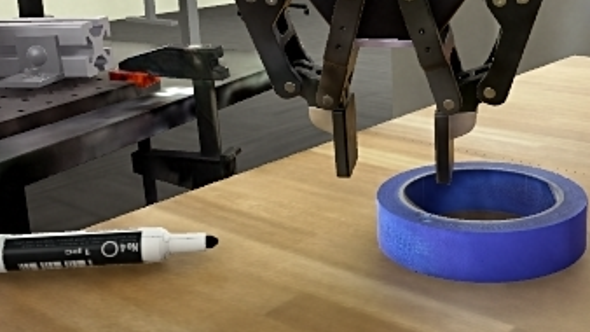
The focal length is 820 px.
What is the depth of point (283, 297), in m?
0.361
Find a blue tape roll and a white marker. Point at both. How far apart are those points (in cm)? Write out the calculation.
Blue tape roll: at (564, 217), depth ~ 37.5 cm
White marker: at (32, 259), depth ~ 38.7 cm
Offset across the image ~ 25.0 cm
Depth offset = 38.7 - 37.5 = 1.2 cm
Distance = sqrt(offset across the image**2 + depth offset**2) = sqrt(25.0**2 + 1.2**2) = 25.0 cm
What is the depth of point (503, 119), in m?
0.645
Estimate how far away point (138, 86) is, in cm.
68.3
